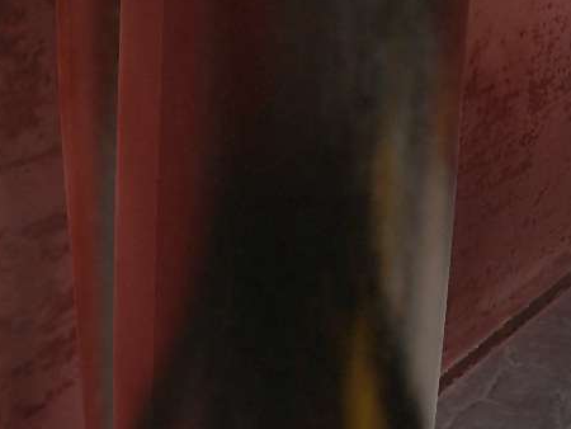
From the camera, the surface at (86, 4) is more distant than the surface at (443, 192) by 14.4 cm.
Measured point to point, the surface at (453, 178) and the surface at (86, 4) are 15.8 cm apart.
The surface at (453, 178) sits 7.4 cm from the camera.
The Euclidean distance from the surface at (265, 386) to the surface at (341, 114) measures 1.9 cm.
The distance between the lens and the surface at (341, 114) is 6.5 cm.
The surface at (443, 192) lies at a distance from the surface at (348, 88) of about 1.2 cm.
